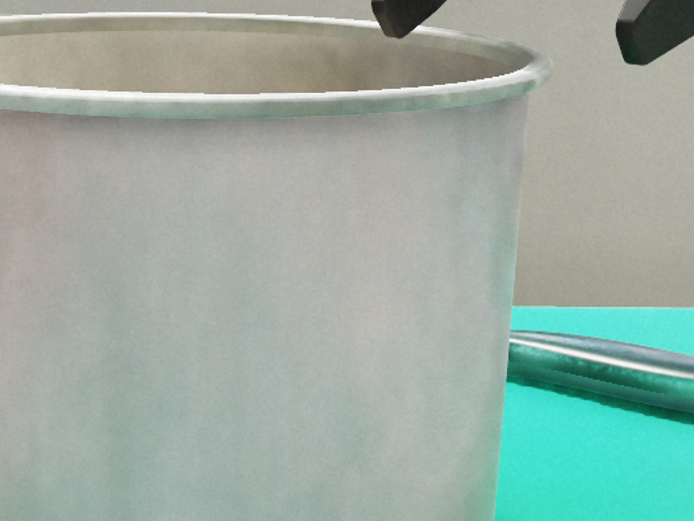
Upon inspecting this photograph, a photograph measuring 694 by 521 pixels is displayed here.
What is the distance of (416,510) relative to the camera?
26.1cm

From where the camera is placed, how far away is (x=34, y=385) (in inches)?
9.22

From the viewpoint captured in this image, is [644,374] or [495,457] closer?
[495,457]

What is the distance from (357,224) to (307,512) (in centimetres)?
6.0

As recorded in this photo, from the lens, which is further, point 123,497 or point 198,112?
point 123,497

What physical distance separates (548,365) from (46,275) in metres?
0.255

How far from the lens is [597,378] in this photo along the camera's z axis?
0.435m

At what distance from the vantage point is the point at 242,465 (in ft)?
0.779

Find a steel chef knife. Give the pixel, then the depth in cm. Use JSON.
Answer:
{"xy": [670, 372], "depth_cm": 42.5}

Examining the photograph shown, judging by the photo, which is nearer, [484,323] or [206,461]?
[206,461]

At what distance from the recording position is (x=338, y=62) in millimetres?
361

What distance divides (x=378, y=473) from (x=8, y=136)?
0.100 metres

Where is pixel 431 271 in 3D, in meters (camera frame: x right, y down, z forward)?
(0.017, 0.002, 0.246)

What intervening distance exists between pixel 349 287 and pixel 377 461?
0.040 metres

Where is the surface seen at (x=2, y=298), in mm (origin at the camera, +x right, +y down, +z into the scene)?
(-66, 7, 231)

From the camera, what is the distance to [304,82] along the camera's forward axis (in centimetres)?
36.7

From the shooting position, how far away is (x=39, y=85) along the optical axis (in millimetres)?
349

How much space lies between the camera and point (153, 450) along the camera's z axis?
23.4cm
